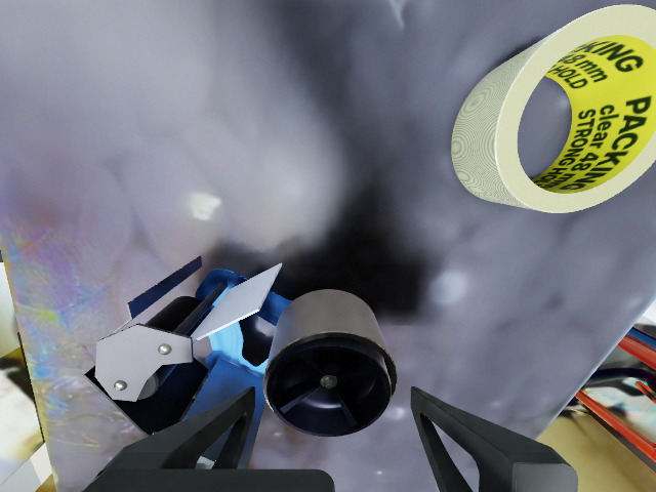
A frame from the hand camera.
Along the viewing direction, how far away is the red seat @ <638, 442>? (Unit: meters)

0.959 meters.

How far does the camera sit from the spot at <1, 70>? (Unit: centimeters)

Roughly 15.5 centimeters from the viewpoint.

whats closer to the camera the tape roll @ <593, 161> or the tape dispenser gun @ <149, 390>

The tape dispenser gun is nearer.

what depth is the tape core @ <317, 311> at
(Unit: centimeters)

It's about 14.5 centimeters away.

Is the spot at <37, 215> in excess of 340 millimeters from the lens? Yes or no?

no

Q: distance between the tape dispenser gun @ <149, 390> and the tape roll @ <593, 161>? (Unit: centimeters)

About 30.5 centimeters.

